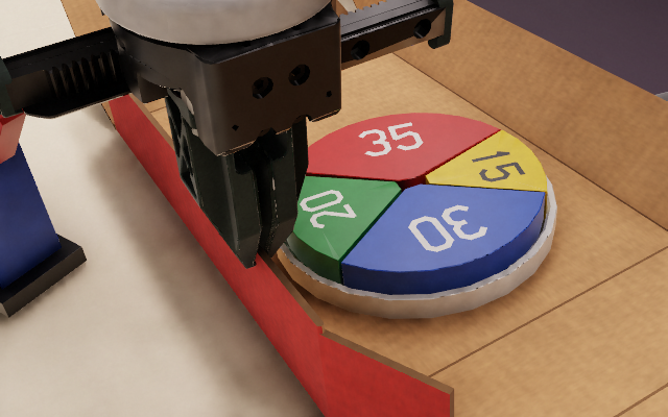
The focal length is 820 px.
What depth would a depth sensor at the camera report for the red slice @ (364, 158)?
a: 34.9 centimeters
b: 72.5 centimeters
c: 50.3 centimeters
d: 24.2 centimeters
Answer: a
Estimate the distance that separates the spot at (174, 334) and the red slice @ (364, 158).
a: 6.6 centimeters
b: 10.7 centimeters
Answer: b
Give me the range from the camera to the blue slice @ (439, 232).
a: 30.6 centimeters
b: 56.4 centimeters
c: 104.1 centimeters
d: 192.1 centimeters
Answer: a
